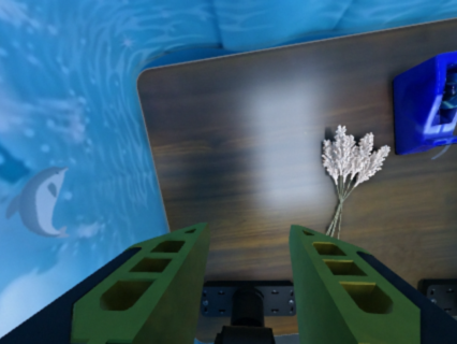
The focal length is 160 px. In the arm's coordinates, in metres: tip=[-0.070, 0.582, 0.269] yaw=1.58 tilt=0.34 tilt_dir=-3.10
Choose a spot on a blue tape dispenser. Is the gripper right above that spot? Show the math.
Blue tape dispenser: pixel (423, 92)
Going straight down, the gripper lands at: (252, 174)
Error right in the picture ≈ 0.256 m
Error up in the picture ≈ 0.139 m
Picture right, in the arm's axes = (cos(yaw), sin(yaw)) = (cos(1.58), sin(1.58)) = (-0.009, 1.000)
Picture up, in the arm's axes = (-sin(yaw), cos(yaw)) = (-1.000, -0.009)
Move = error right × picture right + error up × picture up = 0.256 × (-0.009, 1.000) + 0.139 × (-1.000, -0.009) = (-0.141, 0.255) m
Target = tip + move = (-0.070, 0.582) + (-0.141, 0.255) = (-0.211, 0.837) m
Distance to move = √((-0.141)² + 0.255²) = 0.291 m
Lined up (within 0.02 m)? 0.291 ≥ 0.02, so no
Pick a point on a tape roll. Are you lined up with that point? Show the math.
Tape roll: pixel (452, 90)
Going straight down, the gripper lands at: (252, 174)
Error right in the picture ≈ 0.271 m
Error up in the picture ≈ 0.135 m
Picture right, in the arm's axes = (cos(yaw), sin(yaw)) = (cos(1.58), sin(1.58)) = (-0.009, 1.000)
Picture up, in the arm's axes = (-sin(yaw), cos(yaw)) = (-1.000, -0.009)
Move = error right × picture right + error up × picture up = 0.271 × (-0.009, 1.000) + 0.135 × (-1.000, -0.009) = (-0.137, 0.270) m
Target = tip + move = (-0.070, 0.582) + (-0.137, 0.270) = (-0.207, 0.852) m
Distance to move = √((-0.137)² + 0.270²) = 0.303 m
Lined up (within 0.02 m)? 0.303 ≥ 0.02, so no
